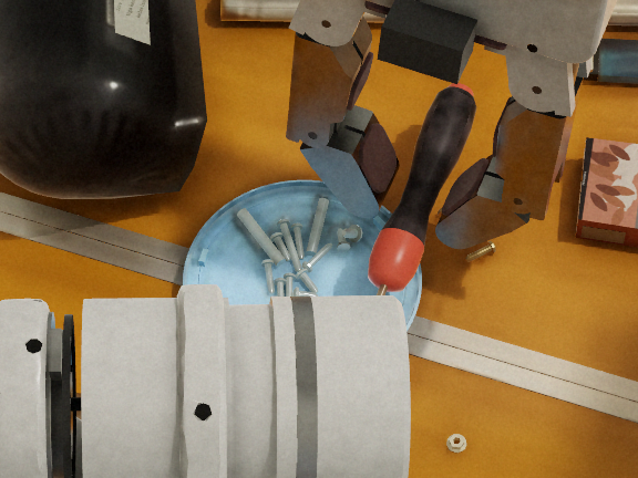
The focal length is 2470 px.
what is distance of the long screwdriver at pixel column 435, row 158 to the camera
[A] 4.3 ft
[B] 2.3 ft
A
depth of the point at column 381, row 340
[A] 4.4 ft
[B] 1.4 ft
[C] 7.8 ft
[D] 2.4 ft
D
distance from the screw at pixel column 285, row 231 to the dark blue lighter at pixel column 634, row 58?
[A] 1.3 ft
[B] 0.7 ft
B
depth from camera for the dark blue lighter at pixel column 634, row 58
[A] 4.5 ft
[B] 2.9 ft
A
I need the actual distance from the point at column 299, row 312 to the long screwdriver at pixel column 435, row 158, not the on-screen one.
[A] 1.0 ft
[B] 1.8 ft
[C] 0.6 ft
[D] 0.3 ft
B
